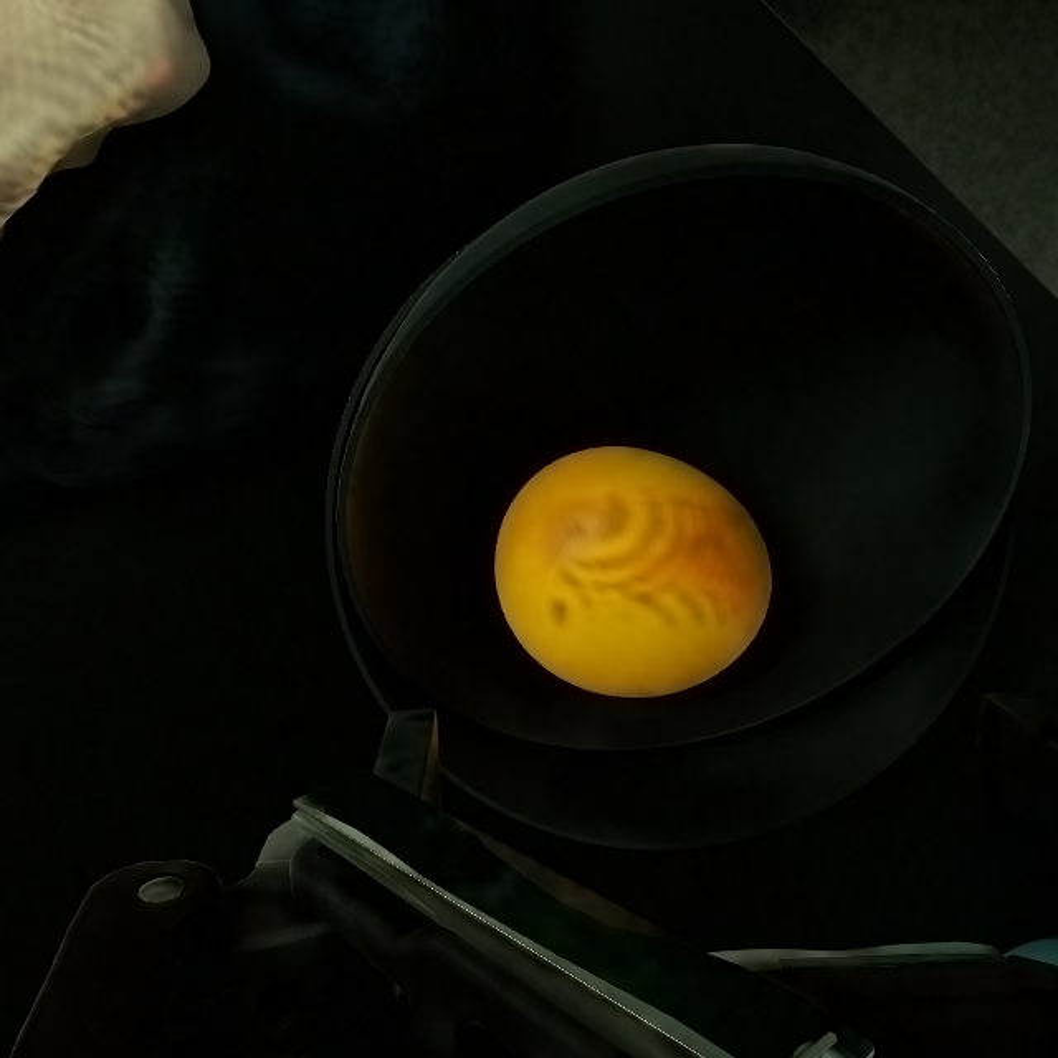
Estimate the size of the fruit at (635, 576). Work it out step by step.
True span ≈ 7.0 cm
Edge pixels: (507, 512), (754, 636)
Span in pixels = √((754 − 507)² + (636 − 512)²) = 276 px
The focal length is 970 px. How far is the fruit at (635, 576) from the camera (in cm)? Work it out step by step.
Distance = focal length × true span ÷ span in pixels = 970 × 7.0 ÷ 276 = 24.6 cm
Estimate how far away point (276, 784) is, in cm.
31.4
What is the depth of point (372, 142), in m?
0.227
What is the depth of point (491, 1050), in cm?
8.8
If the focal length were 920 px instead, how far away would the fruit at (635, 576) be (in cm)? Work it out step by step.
Distance = focal length × true span ÷ span in pixels = 920 × 7.0 ÷ 276 = 23.3 cm
